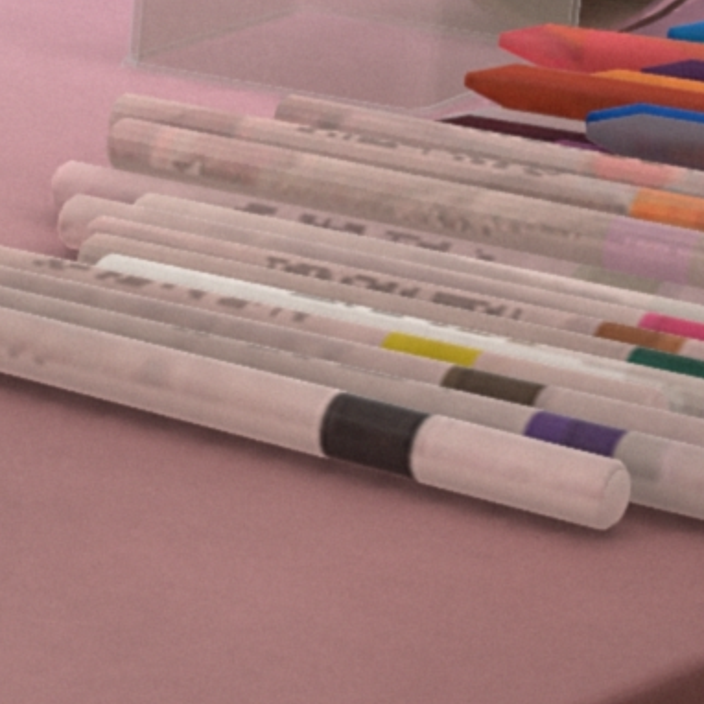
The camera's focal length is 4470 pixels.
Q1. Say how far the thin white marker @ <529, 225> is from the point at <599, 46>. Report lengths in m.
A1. around 0.160 meters

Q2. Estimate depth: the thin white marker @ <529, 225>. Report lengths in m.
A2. around 0.676 meters

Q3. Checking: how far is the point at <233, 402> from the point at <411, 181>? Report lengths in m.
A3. around 0.106 meters

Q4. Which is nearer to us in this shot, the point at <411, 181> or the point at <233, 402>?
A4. the point at <233, 402>

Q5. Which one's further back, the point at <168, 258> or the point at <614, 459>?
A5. the point at <168, 258>

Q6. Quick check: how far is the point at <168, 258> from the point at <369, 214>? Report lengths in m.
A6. around 0.046 meters

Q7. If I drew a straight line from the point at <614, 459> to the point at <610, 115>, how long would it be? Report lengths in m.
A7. around 0.207 meters

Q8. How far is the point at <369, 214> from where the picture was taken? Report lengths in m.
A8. around 0.689 meters

